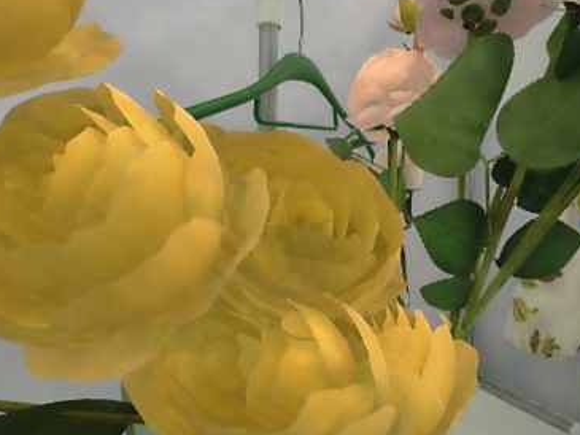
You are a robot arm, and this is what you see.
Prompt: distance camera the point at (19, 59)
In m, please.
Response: 0.050

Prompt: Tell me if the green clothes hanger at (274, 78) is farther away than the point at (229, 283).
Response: yes

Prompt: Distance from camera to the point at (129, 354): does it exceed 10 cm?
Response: no

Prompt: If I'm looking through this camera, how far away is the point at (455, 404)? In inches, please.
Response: 4.1

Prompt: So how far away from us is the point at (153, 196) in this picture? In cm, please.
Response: 5.0

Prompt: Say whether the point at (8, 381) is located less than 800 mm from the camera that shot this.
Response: yes

